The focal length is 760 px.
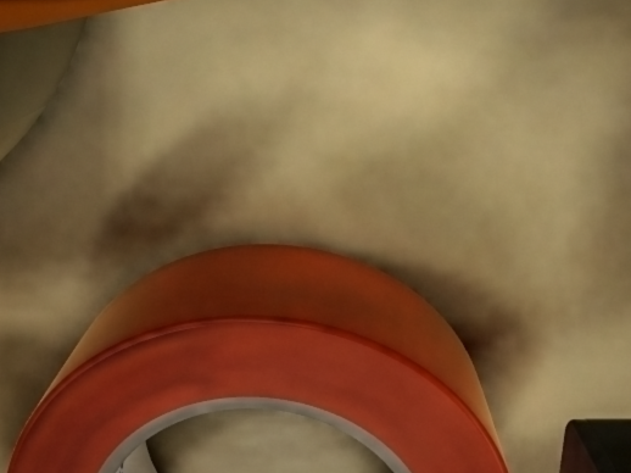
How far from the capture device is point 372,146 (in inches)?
3.29

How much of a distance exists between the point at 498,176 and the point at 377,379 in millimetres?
28

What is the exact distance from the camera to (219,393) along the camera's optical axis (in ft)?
0.23

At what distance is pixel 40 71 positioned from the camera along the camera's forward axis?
72mm

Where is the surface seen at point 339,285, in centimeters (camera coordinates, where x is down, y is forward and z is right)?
(0.5, 7.8, 0.2)

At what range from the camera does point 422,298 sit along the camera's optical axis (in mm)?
88

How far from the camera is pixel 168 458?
98 millimetres

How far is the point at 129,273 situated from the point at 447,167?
0.127 ft

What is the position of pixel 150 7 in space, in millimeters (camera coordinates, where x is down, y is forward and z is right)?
(-24, 79, -17)

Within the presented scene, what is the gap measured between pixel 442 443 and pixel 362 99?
36 mm

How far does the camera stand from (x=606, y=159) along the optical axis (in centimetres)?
8.3

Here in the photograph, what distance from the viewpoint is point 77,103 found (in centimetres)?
8.3

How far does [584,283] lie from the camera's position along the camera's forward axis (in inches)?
3.48

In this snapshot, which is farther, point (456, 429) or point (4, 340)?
point (4, 340)
